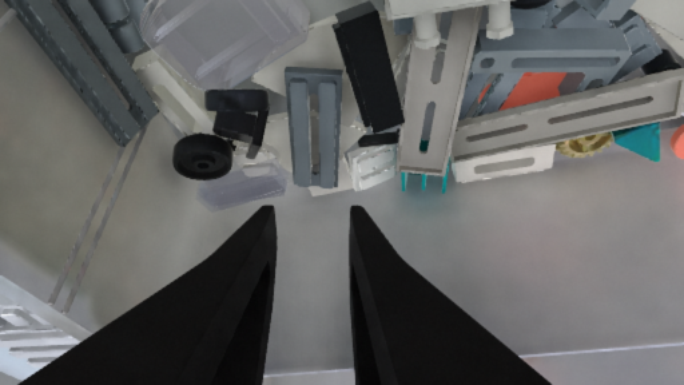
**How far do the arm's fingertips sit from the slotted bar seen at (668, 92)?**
around 10.2 cm

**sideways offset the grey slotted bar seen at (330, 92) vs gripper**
right by 0.5 cm

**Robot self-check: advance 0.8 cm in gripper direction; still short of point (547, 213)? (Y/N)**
Y

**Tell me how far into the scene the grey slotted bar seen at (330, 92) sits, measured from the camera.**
around 12.2 cm

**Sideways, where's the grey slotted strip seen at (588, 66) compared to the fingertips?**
right by 7.3 cm

